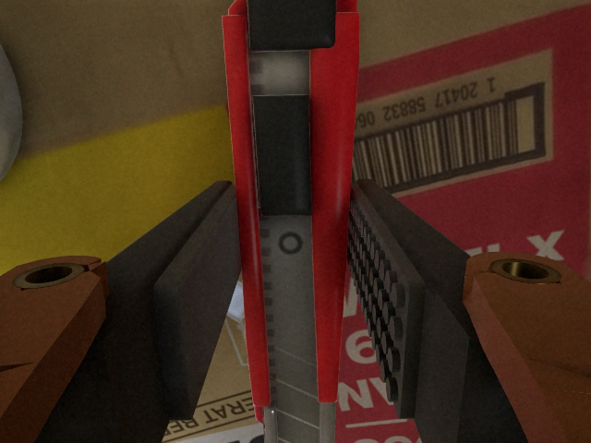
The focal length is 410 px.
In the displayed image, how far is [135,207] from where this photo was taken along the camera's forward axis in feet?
0.53

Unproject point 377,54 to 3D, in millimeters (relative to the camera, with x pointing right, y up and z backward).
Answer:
(26, 53, -132)

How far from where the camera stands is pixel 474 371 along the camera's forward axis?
37 millimetres

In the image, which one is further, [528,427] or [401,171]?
[401,171]

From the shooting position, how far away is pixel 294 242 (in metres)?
0.10

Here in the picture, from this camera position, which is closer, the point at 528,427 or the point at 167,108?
the point at 528,427

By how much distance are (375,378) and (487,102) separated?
12.5cm

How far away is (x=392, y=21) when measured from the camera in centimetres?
12.8

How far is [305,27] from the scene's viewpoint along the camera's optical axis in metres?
0.08

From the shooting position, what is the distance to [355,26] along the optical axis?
0.276ft

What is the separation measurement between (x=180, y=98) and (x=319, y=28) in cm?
7.4

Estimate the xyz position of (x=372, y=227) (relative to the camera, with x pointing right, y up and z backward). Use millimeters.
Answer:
(14, -1, -74)

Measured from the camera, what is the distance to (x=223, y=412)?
0.20 meters

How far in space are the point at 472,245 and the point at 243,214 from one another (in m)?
0.10

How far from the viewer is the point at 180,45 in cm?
13.5

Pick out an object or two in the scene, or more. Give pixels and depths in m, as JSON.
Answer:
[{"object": "red utility knife", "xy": [295, 175], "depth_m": 0.091}]

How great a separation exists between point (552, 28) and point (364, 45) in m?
0.06

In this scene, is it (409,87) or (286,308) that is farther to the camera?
(409,87)
